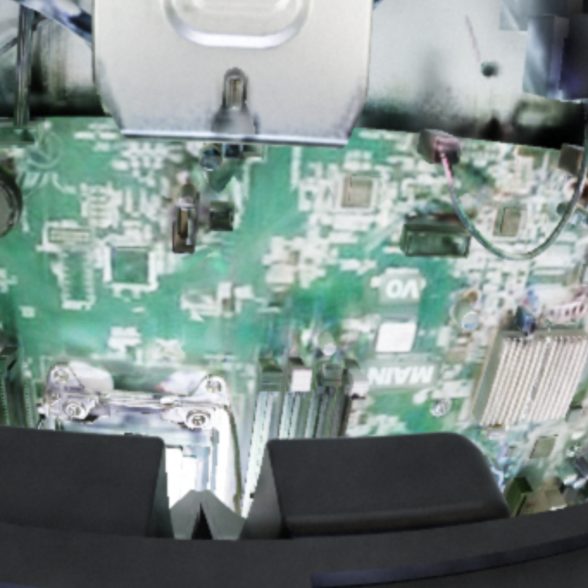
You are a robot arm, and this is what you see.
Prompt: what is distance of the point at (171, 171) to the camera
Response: 7.0 inches from the camera.

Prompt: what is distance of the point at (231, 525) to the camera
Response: 4.0 inches from the camera.

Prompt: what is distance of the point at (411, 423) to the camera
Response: 9.2 inches from the camera.

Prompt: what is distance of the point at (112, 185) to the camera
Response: 7.0 inches from the camera.

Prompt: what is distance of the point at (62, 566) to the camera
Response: 1.3 inches from the camera.

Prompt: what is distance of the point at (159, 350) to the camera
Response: 8.1 inches from the camera.

